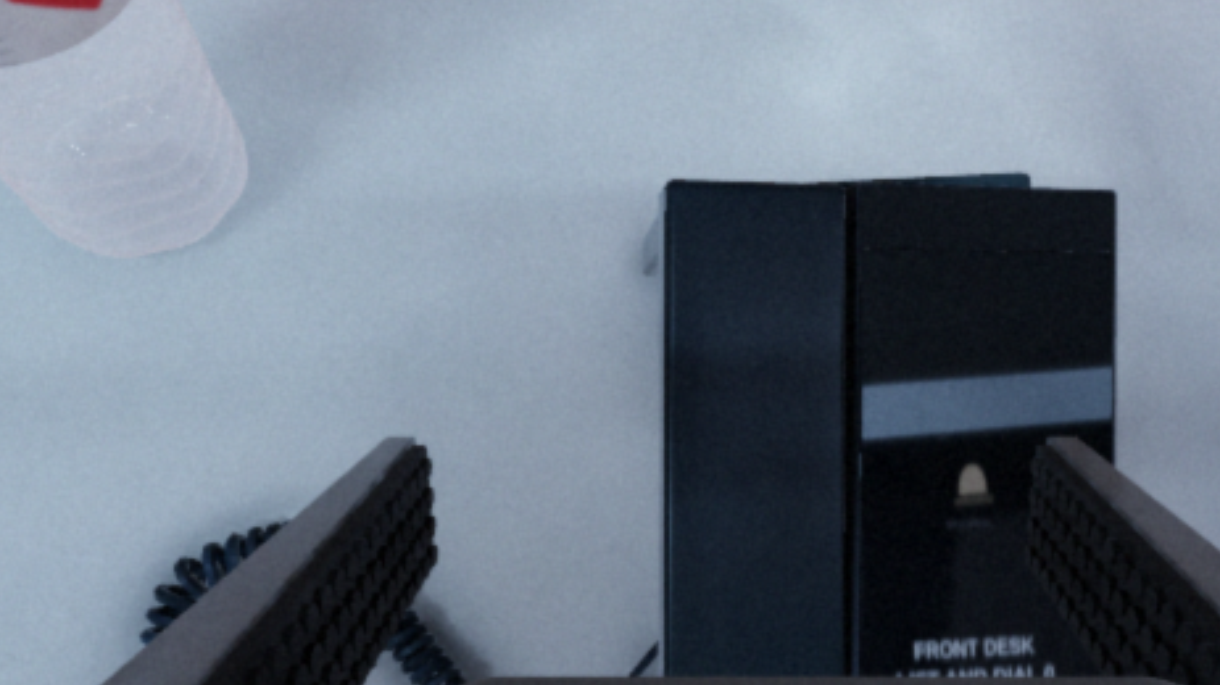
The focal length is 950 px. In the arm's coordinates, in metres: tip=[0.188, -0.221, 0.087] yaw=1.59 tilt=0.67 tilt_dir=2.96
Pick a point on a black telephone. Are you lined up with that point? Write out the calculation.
Black telephone: at (768, 409)
Spot straight below the gripper: (677, 548)
Error right in the image: about 0.021 m
Error up in the image: about 0.032 m
Image right, in the arm's axes = (cos(yaw), sin(yaw)) = (cos(1.59), sin(1.59)) = (-0.019, 1.000)
Image up, in the arm's axes = (-sin(yaw), cos(yaw)) = (-1.000, -0.019)
Move = error right * image right + error up * image up = 0.021 * (-0.019, 1.000) + 0.032 * (-1.000, -0.019) = (-0.032, 0.020) m
New position = tip + move = (0.188, -0.221) + (-0.032, 0.020) = (0.156, -0.201) m
Length of the move = sqrt((-0.032)^2 + 0.020^2) = 0.038 m
Lined up (within 0.02 m)? 0.038 >= 0.02, so no
